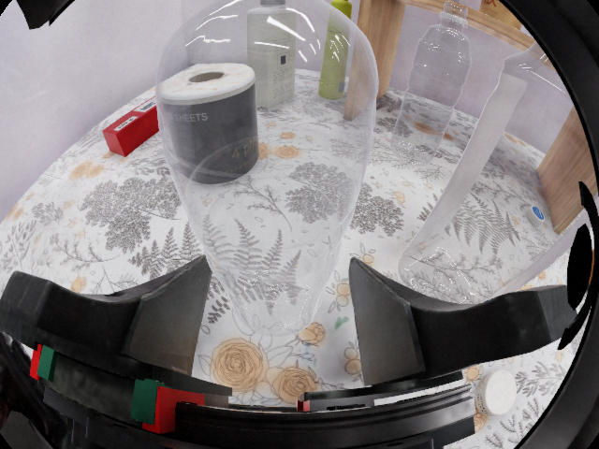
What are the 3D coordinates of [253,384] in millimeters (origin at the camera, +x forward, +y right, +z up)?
(142, -31, -107)

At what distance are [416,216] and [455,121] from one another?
0.33 m

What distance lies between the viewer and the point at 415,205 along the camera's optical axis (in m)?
0.25

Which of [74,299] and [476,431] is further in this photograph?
[476,431]

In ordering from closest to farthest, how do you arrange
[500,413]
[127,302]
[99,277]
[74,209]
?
[127,302] < [500,413] < [99,277] < [74,209]

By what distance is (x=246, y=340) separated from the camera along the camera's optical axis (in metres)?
0.16

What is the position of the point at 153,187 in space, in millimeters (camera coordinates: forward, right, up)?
(253, -166, 42)

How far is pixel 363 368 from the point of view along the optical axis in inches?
4.49

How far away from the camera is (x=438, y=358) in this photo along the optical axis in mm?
60

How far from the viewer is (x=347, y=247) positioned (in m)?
0.22

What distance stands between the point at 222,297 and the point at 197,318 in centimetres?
5.8

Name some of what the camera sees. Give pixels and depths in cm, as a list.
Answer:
- red box (133, 123): 27.8 cm
- small clear bottle (437, 61): 18.7 cm
- white bottle cap (495, 396): 11.8 cm

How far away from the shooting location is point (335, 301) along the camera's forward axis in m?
0.18

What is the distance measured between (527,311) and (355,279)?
0.353ft

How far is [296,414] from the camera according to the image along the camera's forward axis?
2.9 cm

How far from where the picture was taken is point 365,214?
0.789ft

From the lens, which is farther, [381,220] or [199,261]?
[381,220]

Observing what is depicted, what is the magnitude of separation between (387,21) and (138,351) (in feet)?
1.50
